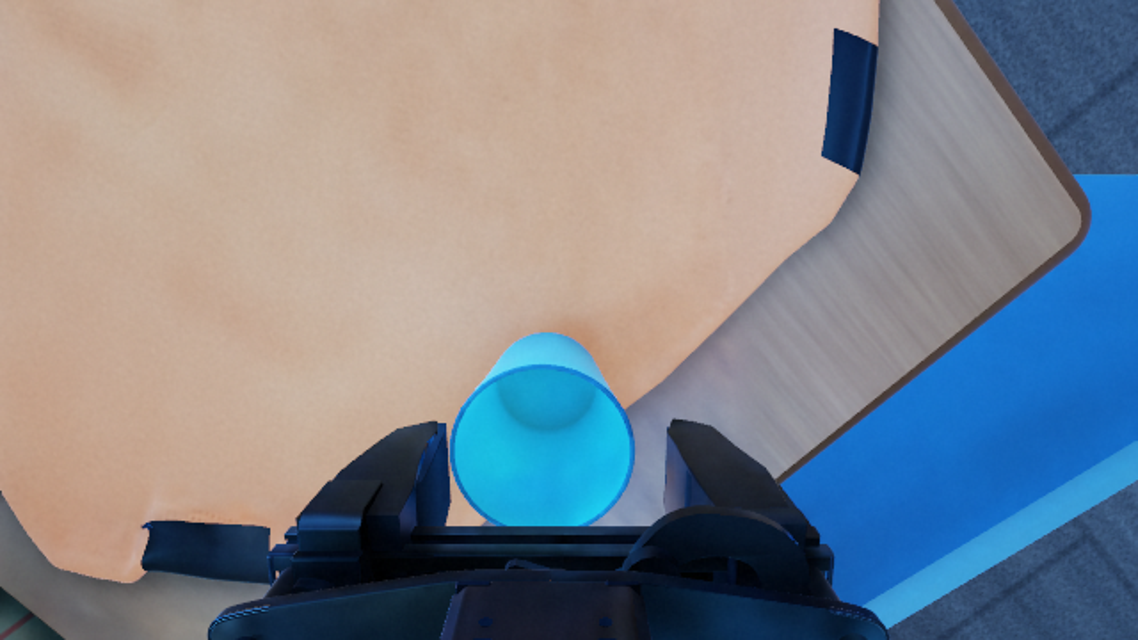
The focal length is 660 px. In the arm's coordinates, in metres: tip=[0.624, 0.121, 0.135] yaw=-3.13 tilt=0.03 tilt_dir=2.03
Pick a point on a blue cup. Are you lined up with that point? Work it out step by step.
Blue cup: at (523, 447)
Going straight down, the gripper lands at: (557, 408)
Gap right in the image ≈ -0.010 m
Gap up in the image ≈ -0.007 m
Image right, in the arm's axes = (cos(yaw), sin(yaw)) = (cos(-3.13), sin(-3.13)) = (-1.000, -0.012)
Image up, in the arm's axes = (-sin(yaw), cos(yaw)) = (0.012, -1.000)
Move = gap right * image right + gap up * image up = -0.010 * (-1.000, -0.012) + (-0.007) * (0.012, -1.000) = (0.010, 0.007) m
Target = tip + move = (0.624, 0.121) + (0.010, 0.007) = (0.634, 0.128) m
Distance to move = sqrt(0.010^2 + 0.007^2) = 0.012 m
Lined up (within 0.02 m)? 0.012 < 0.02, so yes
